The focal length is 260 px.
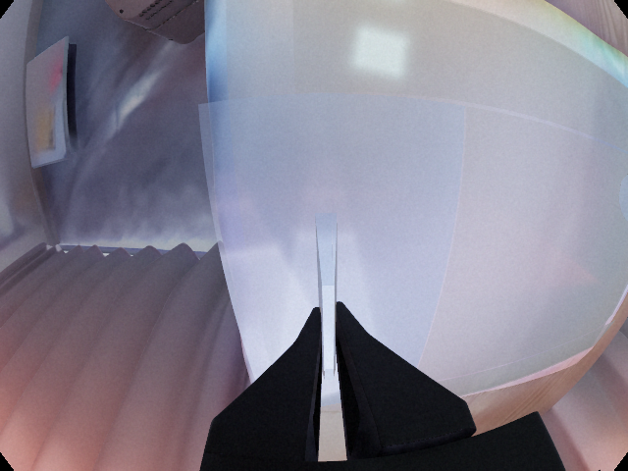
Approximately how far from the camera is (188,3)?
0.41 meters

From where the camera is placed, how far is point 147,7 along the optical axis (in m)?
0.34

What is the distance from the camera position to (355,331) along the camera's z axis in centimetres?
7.8

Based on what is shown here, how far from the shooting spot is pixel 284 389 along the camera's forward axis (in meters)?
0.05

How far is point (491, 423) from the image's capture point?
0.28m

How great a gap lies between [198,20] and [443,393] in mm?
861

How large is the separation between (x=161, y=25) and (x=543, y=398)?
1.16 metres

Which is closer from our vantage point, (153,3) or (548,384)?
(548,384)

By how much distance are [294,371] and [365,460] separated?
31 mm

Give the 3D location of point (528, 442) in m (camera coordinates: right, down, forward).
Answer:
(0.041, 0.040, 0.027)

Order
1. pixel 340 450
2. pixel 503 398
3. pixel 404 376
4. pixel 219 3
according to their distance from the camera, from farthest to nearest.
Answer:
pixel 340 450 > pixel 503 398 > pixel 219 3 > pixel 404 376

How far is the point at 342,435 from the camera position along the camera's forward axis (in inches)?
10.17

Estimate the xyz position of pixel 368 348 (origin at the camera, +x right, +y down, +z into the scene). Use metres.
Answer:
(0.015, 0.031, 0.065)

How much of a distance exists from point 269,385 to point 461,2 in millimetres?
166

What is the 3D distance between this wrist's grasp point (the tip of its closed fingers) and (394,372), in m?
0.06

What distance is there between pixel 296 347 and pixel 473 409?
33.3 centimetres

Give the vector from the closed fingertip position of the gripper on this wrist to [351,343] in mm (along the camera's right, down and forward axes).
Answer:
(4, -5, -44)

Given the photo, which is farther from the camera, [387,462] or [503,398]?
[503,398]

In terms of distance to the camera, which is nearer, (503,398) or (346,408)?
(346,408)

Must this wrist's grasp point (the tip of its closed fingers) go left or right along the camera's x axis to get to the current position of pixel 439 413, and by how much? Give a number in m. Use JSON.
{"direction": "right", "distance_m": 0.017}

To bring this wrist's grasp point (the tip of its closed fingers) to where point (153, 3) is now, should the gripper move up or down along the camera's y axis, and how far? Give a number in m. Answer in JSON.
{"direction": "up", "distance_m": 0.551}

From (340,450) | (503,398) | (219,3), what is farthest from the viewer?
(340,450)

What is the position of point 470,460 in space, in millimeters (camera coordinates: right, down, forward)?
(28, 40, 29)

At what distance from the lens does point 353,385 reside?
6.0 centimetres

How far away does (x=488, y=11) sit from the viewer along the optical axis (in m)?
0.07

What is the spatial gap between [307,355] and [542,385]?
425 millimetres

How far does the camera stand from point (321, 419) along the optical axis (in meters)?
0.23
